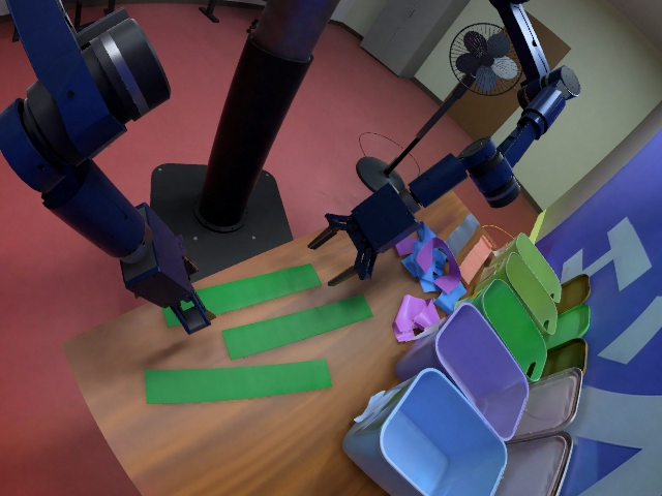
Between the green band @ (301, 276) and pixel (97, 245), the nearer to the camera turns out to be pixel (97, 245).
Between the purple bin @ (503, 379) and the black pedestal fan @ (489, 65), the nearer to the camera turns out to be the purple bin.
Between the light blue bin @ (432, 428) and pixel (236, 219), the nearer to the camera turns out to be the light blue bin @ (432, 428).
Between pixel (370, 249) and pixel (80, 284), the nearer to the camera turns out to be pixel (370, 249).
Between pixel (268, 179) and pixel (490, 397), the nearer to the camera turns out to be pixel (490, 397).
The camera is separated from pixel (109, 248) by 21.4 cm.
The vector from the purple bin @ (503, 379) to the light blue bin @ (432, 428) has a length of 19.3 cm.
